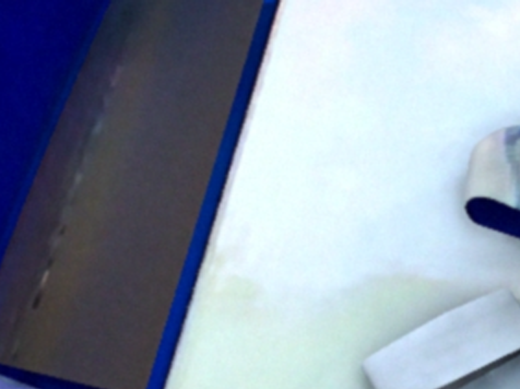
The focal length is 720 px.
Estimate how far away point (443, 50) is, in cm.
43.9
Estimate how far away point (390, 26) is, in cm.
46.0
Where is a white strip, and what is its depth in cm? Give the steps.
Position in the image: (493, 341)
Endpoints: (435, 319), (470, 382)
Size in pixels = √((470 − 435)² + (382 − 319)²) = 72 px
True size ≈ 3.6 cm
Depth = focal length × true size / size in pixels = 720 × 3.6 / 72 = 36.0 cm
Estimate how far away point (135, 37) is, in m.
0.984
